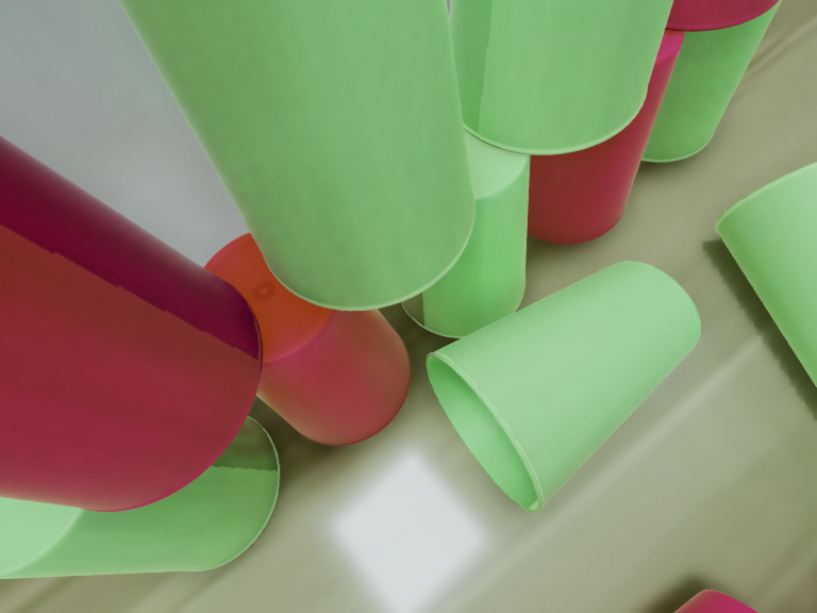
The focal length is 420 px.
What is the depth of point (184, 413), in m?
0.080
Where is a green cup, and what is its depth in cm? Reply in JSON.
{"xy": [564, 387], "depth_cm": 12.1}
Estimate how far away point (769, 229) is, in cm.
15.2
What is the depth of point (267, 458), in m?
0.167
